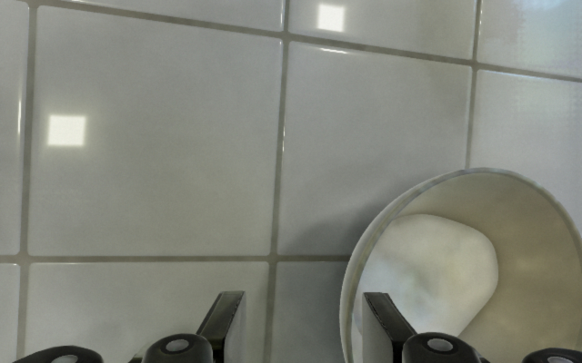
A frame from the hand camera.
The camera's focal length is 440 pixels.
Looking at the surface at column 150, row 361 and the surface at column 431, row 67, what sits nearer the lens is the surface at column 150, row 361.
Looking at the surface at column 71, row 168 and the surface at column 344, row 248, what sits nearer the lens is the surface at column 71, row 168.
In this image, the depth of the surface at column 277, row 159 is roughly 22.0 centimetres.
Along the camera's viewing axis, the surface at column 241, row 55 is 21.1 centimetres out.
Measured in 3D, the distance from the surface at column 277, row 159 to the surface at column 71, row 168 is 9.4 centimetres.
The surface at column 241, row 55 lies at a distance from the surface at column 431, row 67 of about 10.6 centimetres.
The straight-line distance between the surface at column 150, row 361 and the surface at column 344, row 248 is 16.7 centimetres.
